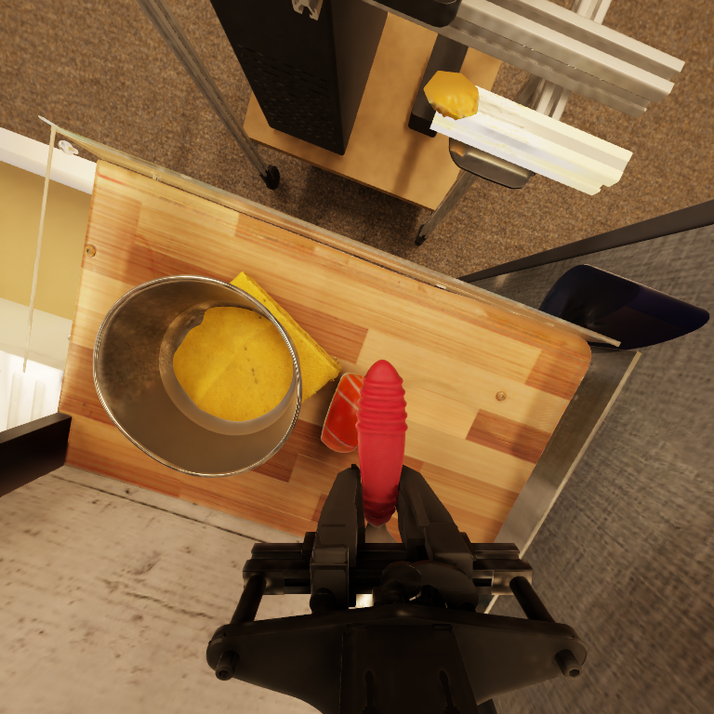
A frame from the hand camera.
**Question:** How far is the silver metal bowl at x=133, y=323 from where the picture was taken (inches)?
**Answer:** 5.6 inches.

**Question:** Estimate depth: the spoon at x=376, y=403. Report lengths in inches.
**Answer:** 4.2 inches.

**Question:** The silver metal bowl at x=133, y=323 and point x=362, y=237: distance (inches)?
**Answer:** 24.8 inches.

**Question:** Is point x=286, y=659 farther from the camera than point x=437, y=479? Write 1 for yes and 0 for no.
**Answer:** 0

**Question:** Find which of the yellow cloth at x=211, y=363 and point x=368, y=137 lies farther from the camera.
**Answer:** Point x=368, y=137.

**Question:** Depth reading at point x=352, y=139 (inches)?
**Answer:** 18.7 inches.

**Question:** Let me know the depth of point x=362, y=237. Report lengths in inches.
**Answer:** 26.2 inches.

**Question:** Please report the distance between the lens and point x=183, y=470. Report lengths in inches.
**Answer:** 5.7 inches.

